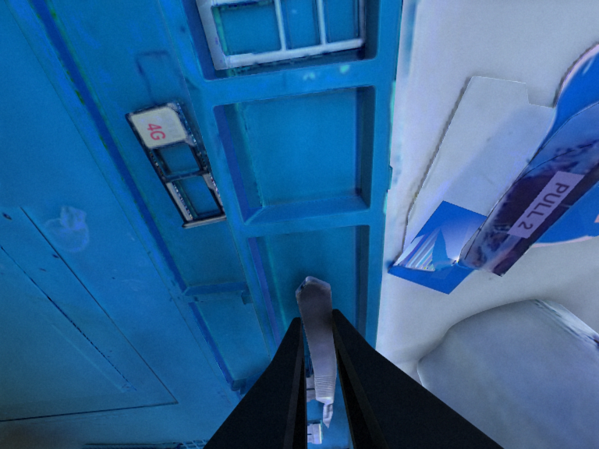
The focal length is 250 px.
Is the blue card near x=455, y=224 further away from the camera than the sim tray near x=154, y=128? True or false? true
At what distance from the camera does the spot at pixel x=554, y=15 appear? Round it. about 6cm
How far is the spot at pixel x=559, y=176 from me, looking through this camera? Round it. about 9cm
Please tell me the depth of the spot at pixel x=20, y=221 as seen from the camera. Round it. about 9cm
